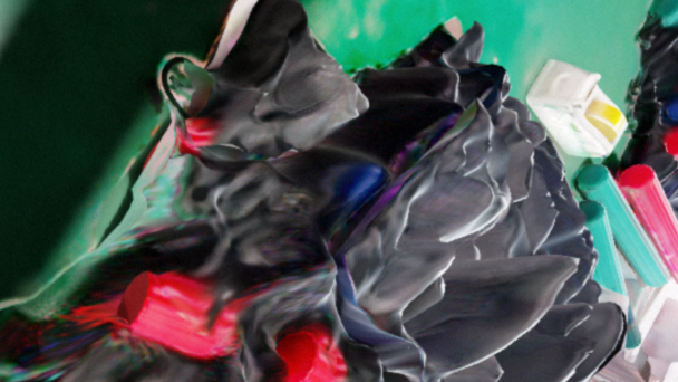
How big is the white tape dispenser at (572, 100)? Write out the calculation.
Real size ≈ 12.2 cm
Endpoints: (545, 65), (612, 151)
Apparent size = √((612 − 545)² + (151 − 65)²) = 109 px
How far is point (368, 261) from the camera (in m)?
0.269
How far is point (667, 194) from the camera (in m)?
0.679
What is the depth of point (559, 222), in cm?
46.3
